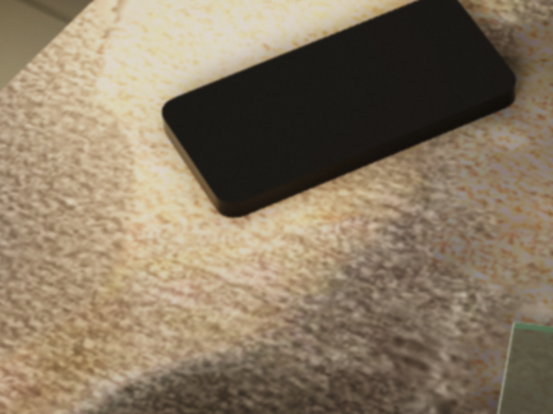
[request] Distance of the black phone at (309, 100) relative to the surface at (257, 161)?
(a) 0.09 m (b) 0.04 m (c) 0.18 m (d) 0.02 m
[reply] b
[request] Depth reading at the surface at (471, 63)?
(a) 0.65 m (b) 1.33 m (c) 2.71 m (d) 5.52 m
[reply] b
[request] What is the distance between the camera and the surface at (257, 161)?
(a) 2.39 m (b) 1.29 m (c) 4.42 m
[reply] b
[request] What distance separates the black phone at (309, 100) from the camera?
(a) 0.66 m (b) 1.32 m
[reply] b
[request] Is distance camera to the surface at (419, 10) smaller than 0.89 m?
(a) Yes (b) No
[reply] b
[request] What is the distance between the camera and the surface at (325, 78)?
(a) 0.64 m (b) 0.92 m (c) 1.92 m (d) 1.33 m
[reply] d
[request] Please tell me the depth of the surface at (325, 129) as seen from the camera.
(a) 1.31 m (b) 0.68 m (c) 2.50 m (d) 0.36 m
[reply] a
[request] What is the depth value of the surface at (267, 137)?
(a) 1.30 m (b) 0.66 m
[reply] a
